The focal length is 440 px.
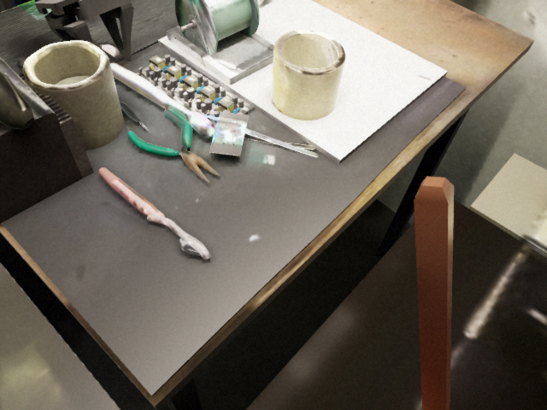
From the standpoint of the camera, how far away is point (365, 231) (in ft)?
4.666

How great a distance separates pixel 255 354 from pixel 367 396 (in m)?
0.670

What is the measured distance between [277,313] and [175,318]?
2.773 feet

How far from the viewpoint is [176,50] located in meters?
0.661

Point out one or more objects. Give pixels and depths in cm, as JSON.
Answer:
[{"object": "green pliers", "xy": [167, 152], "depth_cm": 53.2}, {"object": "beige round cup", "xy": [46, 71], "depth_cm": 51.3}, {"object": "white rod", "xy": [147, 87], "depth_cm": 59.4}]

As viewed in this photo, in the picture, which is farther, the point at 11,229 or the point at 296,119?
the point at 296,119

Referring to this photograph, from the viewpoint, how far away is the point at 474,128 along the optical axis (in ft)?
3.563

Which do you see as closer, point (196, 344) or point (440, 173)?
point (196, 344)

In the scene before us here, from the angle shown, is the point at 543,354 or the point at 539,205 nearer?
the point at 543,354

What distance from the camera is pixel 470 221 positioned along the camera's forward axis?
27.59 inches

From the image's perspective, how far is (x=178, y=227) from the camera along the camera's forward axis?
471 mm

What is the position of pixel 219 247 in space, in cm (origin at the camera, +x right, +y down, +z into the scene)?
(-5.8, 4.5, 46.7)

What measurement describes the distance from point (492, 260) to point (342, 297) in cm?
65.5

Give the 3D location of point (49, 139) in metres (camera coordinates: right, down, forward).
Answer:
(-0.229, -0.067, 0.448)

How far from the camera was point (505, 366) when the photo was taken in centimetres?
56.2

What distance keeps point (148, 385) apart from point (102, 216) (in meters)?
0.194

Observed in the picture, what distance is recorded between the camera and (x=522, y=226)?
693 mm

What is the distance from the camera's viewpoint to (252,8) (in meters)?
0.635
